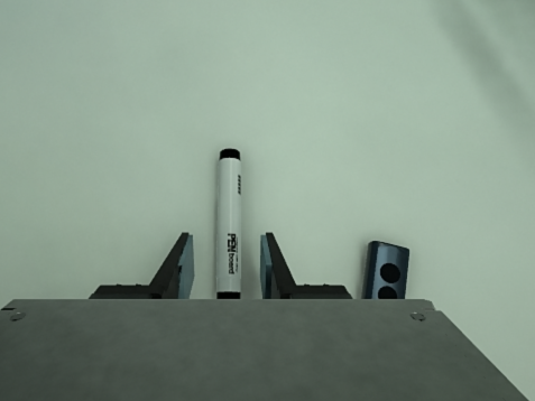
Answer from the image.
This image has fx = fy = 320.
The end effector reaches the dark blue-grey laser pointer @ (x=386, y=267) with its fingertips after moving 0.103 meters to the right, 0.013 meters down and 0.011 meters forward.
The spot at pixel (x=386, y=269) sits 0.212 meters from the camera.
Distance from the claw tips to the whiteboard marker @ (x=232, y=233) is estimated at 0.023 meters.
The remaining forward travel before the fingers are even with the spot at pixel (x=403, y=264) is 0.012 meters.
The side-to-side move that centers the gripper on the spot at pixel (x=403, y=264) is 0.115 meters to the right.
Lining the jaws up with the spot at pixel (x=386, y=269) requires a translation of 0.103 meters to the right and 0.015 meters down.
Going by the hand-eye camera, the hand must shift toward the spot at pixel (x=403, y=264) down.
